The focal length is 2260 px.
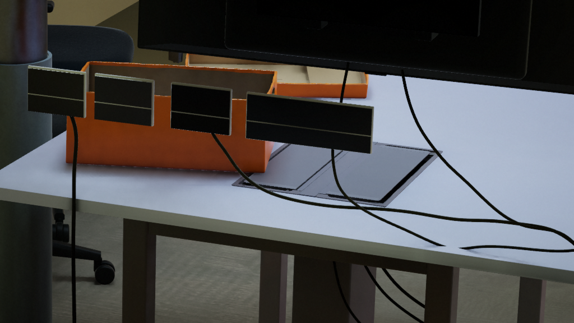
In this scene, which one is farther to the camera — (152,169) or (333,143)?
(152,169)

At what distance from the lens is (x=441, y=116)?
486.1cm

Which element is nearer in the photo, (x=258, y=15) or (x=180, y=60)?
(x=258, y=15)

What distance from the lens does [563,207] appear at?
14.048 ft

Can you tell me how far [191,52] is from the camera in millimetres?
4147

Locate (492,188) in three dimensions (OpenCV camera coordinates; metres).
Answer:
(0.399, 0.053, 4.382)

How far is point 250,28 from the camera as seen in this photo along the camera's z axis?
4057 millimetres

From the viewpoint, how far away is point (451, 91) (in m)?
5.064

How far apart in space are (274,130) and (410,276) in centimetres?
204.1

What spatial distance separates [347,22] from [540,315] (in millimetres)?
1238

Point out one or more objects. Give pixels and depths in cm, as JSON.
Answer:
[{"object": "office chair", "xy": [105, 277], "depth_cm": 587.4}, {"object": "black power cable", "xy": [540, 226], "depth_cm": 394.3}, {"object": "grey cable grommet panel", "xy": [320, 181], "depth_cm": 438.2}, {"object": "cable cover", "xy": [358, 181], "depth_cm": 438.6}]

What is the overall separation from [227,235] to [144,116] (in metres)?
0.289

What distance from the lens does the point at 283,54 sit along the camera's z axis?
13.318 ft

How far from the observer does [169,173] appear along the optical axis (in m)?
4.407

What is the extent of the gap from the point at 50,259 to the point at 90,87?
0.538 m

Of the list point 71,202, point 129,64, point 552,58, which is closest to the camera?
point 552,58

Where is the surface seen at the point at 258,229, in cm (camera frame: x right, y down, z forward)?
(-5.2, 12.3, 412.5)

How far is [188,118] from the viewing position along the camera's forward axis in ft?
13.416
